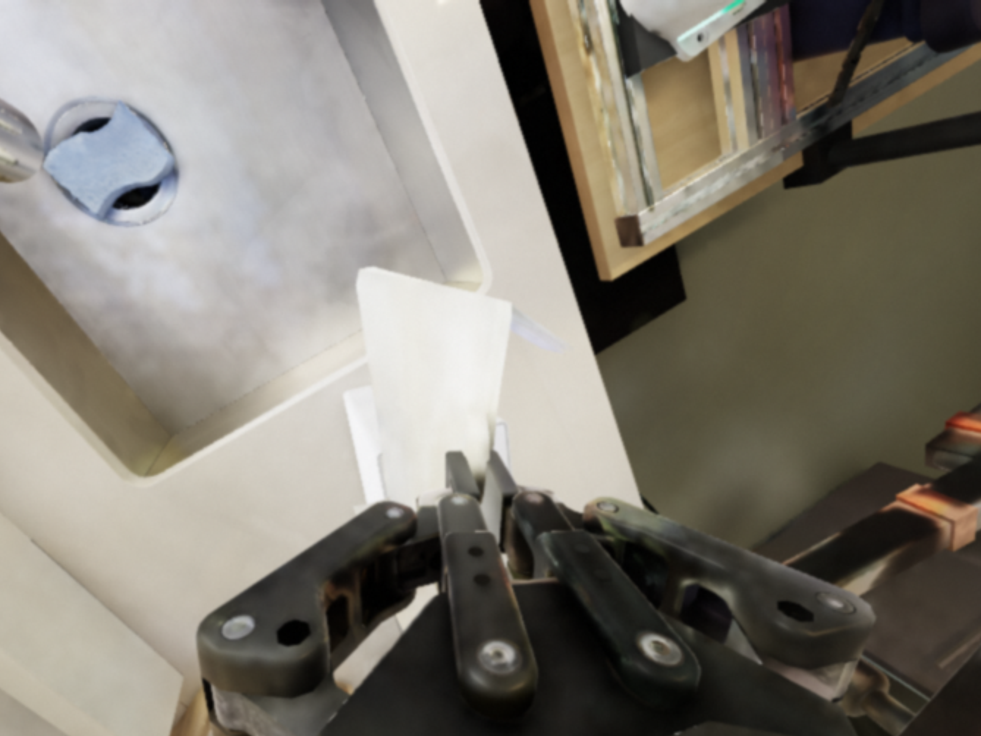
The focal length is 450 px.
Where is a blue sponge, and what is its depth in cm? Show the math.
Location: (138, 162)
Opposite edges: (70, 192), (150, 131)
Span in the image = √((150 − 70)² + (192 − 131)²) = 101 px
True span ≈ 10.5 cm
Depth = focal length × true span ÷ span in the image = 450 × 10.5 ÷ 101 = 46.8 cm
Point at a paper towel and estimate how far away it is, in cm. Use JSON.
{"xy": [427, 381], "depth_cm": 18.8}
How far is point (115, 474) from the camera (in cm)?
42.1
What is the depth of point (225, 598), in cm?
49.1
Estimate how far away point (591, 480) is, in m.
0.59
